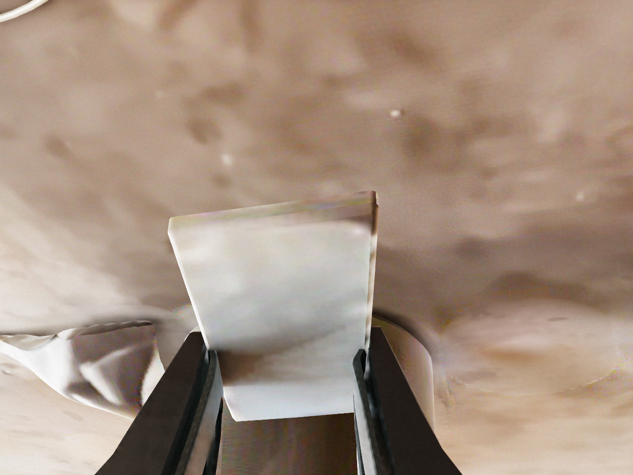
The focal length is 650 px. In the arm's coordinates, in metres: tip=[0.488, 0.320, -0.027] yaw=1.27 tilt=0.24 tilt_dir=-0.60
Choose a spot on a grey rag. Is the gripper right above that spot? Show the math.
Grey rag: at (118, 377)
Going straight down, the gripper lands at: (318, 92)
Error right in the image: about -0.086 m
Error up in the image: about -0.152 m
Image right, in the arm's axes = (cos(yaw), sin(yaw)) = (cos(1.27), sin(1.27)) = (0.296, 0.955)
Image up, in the arm's axes = (-sin(yaw), cos(yaw)) = (-0.955, 0.296)
Move = error right * image right + error up * image up = -0.086 * (0.296, 0.955) + (-0.152) * (-0.955, 0.296) = (0.120, -0.127) m
Goal = tip + move = (0.488, 0.320) + (0.120, -0.127) = (0.608, 0.193) m
Distance to move = sqrt(0.120^2 + (-0.127)^2) = 0.175 m
Lined up (within 0.02 m)? 0.175 >= 0.02, so no
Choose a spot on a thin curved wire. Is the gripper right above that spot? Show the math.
Thin curved wire: at (25, 7)
Going straight down, the gripper lands at: (318, 92)
Error right in the image: about -0.065 m
Error up in the image: about 0.024 m
Image right, in the arm's axes = (cos(yaw), sin(yaw)) = (cos(1.27), sin(1.27)) = (0.296, 0.955)
Image up, in the arm's axes = (-sin(yaw), cos(yaw)) = (-0.955, 0.296)
Move = error right * image right + error up * image up = -0.065 * (0.296, 0.955) + 0.024 * (-0.955, 0.296) = (-0.042, -0.055) m
Goal = tip + move = (0.488, 0.320) + (-0.042, -0.055) = (0.446, 0.265) m
Distance to move = sqrt((-0.042)^2 + (-0.055)^2) = 0.069 m
Lined up (within 0.02 m)? 0.069 >= 0.02, so no
